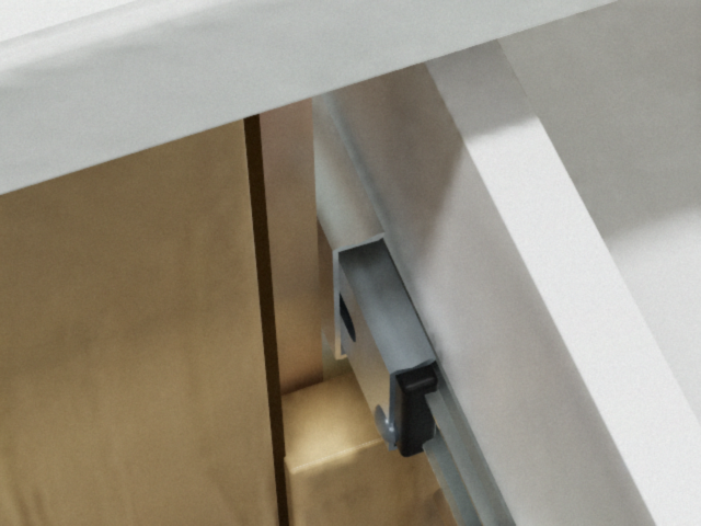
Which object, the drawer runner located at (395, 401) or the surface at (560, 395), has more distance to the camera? drawer runner located at (395, 401)
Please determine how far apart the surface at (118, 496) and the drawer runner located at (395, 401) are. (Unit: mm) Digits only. 62
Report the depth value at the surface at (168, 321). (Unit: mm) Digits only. 389
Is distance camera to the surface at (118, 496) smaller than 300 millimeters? no
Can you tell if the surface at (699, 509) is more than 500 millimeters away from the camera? no
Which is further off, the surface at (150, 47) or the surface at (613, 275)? surface at (613, 275)
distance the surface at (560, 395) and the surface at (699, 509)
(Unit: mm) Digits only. 36
